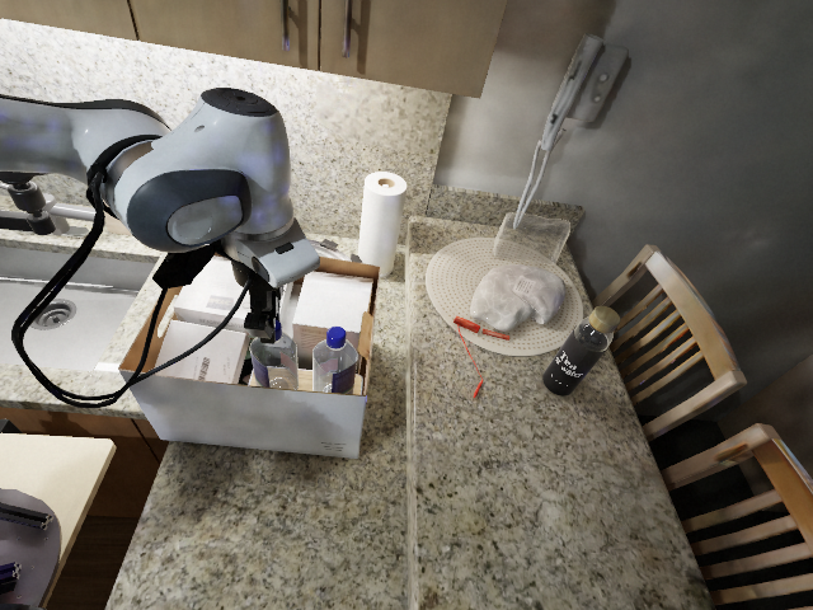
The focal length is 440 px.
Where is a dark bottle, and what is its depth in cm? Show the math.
Position in the image: (581, 338)
Endpoints: (560, 347), (591, 368)
Apparent size = √((591 − 560)² + (368 − 347)²) = 37 px
Physical size ≈ 7.1 cm
Depth = focal length × physical size ÷ apparent size = 440 × 7.1 ÷ 37 = 84.4 cm
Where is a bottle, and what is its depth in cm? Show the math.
Position in the image: (334, 362)
Endpoints: (312, 366), (356, 366)
Apparent size = 356 − 312 = 44 px
Physical size ≈ 7.3 cm
Depth = focal length × physical size ÷ apparent size = 440 × 7.3 ÷ 44 = 73.0 cm
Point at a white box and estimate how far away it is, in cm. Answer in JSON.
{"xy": [334, 421], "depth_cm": 76.9}
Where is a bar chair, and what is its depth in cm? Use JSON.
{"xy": [705, 328], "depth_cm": 105.5}
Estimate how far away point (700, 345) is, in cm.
106.0
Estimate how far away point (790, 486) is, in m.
0.81
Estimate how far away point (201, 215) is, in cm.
40.1
